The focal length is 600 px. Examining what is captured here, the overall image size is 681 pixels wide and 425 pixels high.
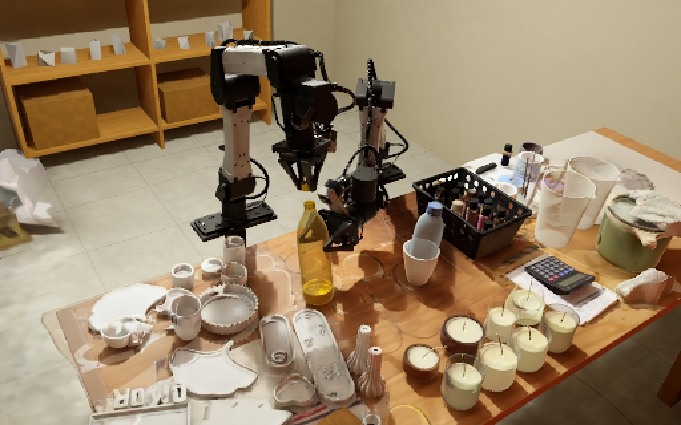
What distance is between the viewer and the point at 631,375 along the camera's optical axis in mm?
2271

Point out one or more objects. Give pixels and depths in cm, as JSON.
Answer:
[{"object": "white oval candle holder tray", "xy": [277, 332], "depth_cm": 123.8}, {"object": "yellow bottle", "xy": [318, 274], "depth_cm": 126.0}, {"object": "white ginkgo leaf dish", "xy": [189, 369], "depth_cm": 113.8}, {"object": "green pot", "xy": [639, 242], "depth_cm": 141.5}, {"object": "plastic pitcher", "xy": [560, 199], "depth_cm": 144.4}, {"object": "white fluted round dish", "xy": [224, 300], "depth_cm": 130.1}]

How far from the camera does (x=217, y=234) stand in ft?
4.917

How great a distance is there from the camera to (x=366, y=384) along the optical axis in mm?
1108

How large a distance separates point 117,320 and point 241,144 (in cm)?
47.3

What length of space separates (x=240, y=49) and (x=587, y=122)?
199.5 cm

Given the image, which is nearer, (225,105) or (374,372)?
(374,372)

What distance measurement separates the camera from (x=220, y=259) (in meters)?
1.394

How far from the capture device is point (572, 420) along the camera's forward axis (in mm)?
2084

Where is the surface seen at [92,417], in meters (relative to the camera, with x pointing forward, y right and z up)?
(1.031, -0.428, -0.354)

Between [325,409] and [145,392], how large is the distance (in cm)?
32.9

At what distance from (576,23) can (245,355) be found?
85.96 inches

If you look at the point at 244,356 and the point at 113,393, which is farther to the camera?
the point at 244,356

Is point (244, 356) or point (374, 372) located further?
point (244, 356)

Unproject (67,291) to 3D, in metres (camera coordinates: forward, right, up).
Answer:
(2.478, -1.133, -0.328)

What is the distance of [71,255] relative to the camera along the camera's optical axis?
8.762ft

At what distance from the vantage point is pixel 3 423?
1.950 meters

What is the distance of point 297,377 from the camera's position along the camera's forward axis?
1.132m
